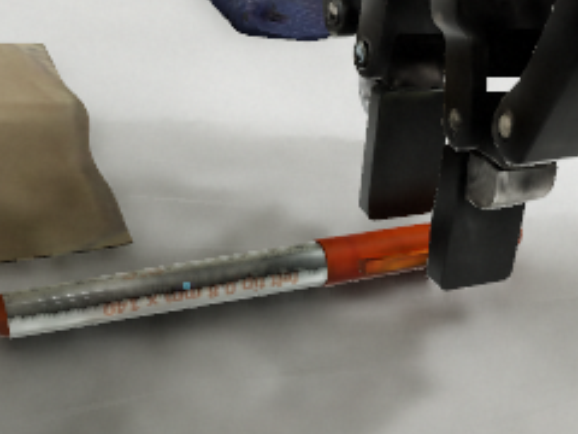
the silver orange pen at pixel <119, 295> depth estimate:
22 cm
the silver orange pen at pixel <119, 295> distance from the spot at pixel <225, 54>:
21 cm
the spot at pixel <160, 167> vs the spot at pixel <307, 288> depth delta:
6 cm
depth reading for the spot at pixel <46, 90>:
34 cm
